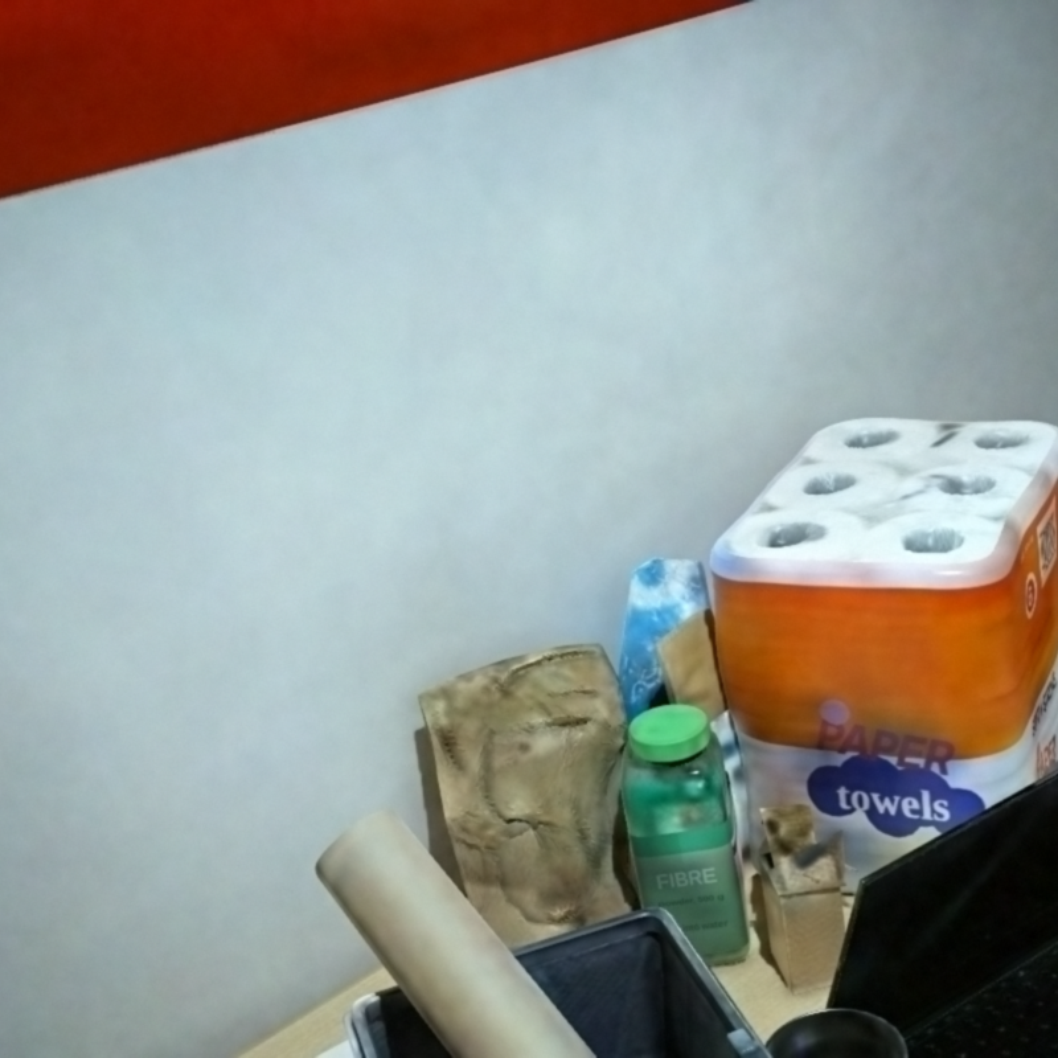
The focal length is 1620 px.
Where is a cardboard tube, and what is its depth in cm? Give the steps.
Position in the image: (462, 989)
Edge pixels: (406, 996), (490, 927)
Size in the image = sqrt((490 - 406)**2 + (996 - 927)**2) = 109 px
True size ~ 4.5 cm
Depth = focal length * true size / size in the image = 1620 * 4.5 / 109 = 66.9 cm
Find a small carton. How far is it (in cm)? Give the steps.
Position in the image: (811, 931)
Edge pixels: (800, 804), (825, 986)
Size in the image = sqrt((825 - 800)**2 + (986 - 804)**2) = 184 px
True size ~ 13.6 cm
Depth = focal length * true size / size in the image = 1620 * 13.6 / 184 = 119.7 cm
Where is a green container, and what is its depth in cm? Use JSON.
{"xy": [696, 854], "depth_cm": 122.0}
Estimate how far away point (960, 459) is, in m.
1.369
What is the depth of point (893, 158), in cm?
157.0
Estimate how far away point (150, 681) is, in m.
1.145
